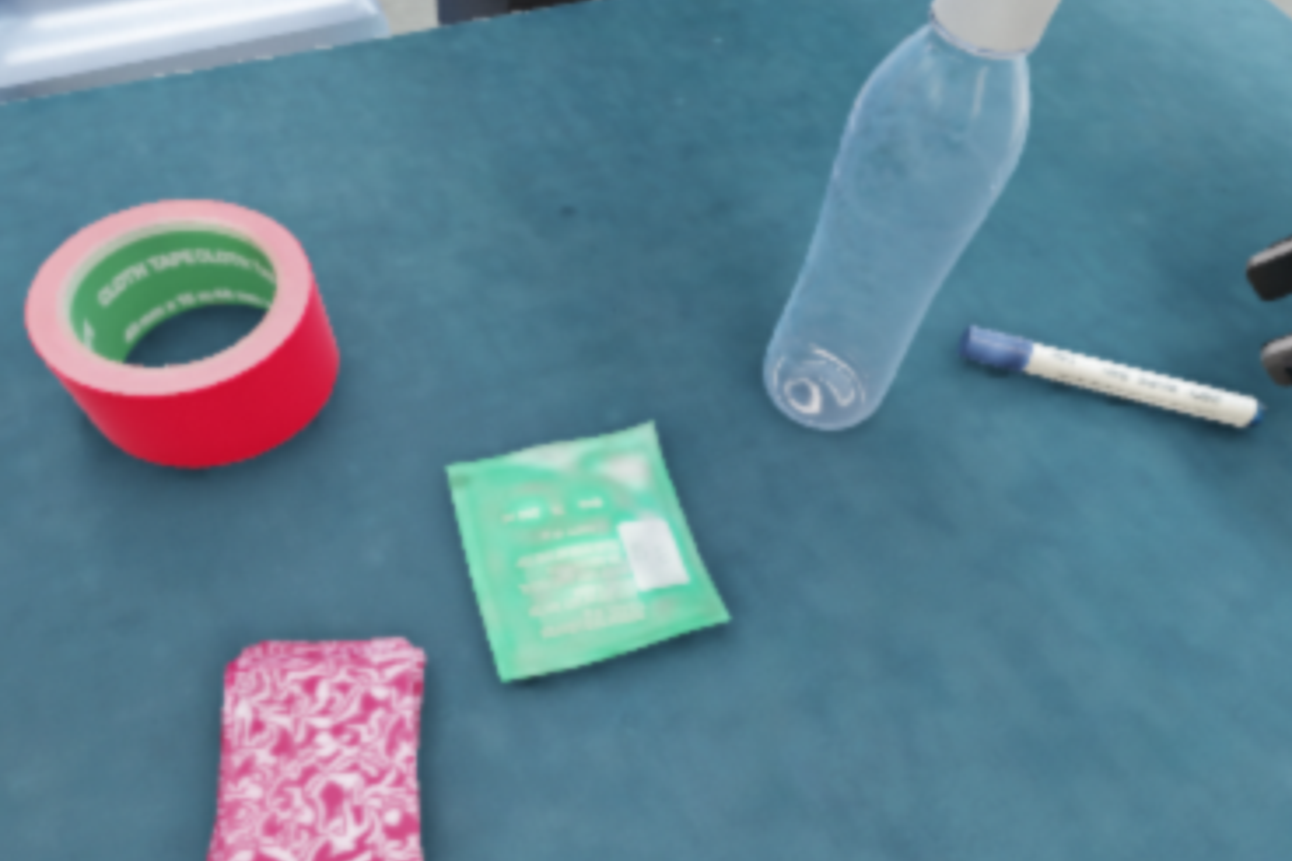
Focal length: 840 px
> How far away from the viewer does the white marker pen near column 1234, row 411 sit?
38.8 centimeters
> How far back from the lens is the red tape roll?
34.7 centimeters
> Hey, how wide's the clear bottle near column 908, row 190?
5.0 centimeters
